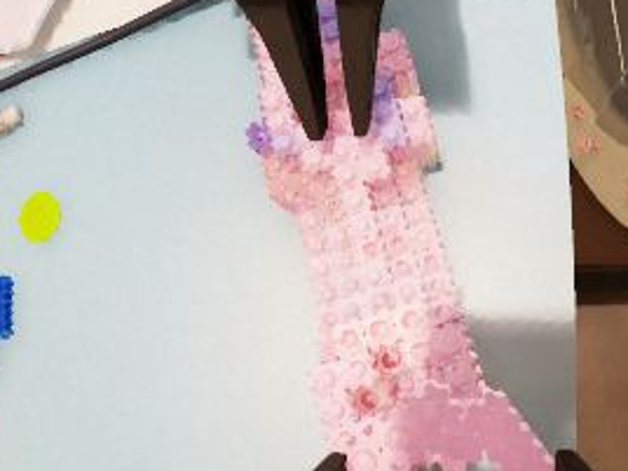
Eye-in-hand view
<question>Depth of the black cable at x=172, y=10 minus depth of the pink block assembly at x=479, y=427 in mm? Digits only.</question>
<answer>128</answer>
<question>What is the distance between the camera and the purple pencil at x=15, y=113 in mm? Digits only.</question>
<answer>241</answer>
<question>What's the range from the camera to the surface at x=387, y=340 in mm? Digits only.</question>
<answer>144</answer>
<question>Of the surface at x=394, y=429 and the surface at x=392, y=130, which lies nearer to the camera?</question>
<answer>surface at x=394, y=429</answer>
<question>What's the depth to the surface at x=462, y=467 in mm? Digits only.</question>
<answer>105</answer>
<question>How far does the surface at x=401, y=451 lie from the point of view of this shot in mm? Digits only.</question>
<answer>107</answer>
